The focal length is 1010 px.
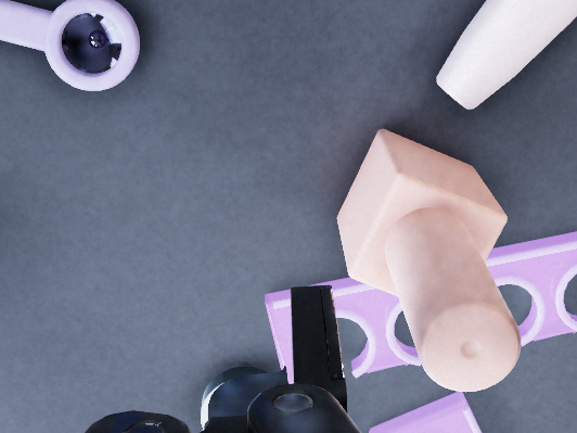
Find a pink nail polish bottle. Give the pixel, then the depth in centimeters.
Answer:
(388, 176), 21.3 centimeters

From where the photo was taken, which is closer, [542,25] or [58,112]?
[542,25]

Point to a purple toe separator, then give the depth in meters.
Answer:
[555,253], 0.246 meters

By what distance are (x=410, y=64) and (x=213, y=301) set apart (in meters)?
0.076

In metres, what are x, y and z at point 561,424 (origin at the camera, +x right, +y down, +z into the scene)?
(0.073, 0.056, 0.271)

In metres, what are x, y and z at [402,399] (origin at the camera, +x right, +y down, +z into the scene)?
(0.030, 0.048, 0.267)

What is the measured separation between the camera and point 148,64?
0.237 metres

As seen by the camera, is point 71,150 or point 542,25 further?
point 71,150

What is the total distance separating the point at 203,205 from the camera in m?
0.248

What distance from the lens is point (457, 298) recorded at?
0.167 meters

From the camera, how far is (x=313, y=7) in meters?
0.233

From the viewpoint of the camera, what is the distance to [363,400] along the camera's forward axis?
10.51 inches

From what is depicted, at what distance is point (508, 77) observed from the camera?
0.224 metres

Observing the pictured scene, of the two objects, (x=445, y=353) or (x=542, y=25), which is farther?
(x=542, y=25)

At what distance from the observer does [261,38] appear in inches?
9.26

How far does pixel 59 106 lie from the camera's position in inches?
9.42

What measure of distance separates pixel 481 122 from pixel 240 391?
0.409 feet

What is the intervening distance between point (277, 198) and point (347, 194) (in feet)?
0.057

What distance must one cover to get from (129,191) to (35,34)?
0.044 meters
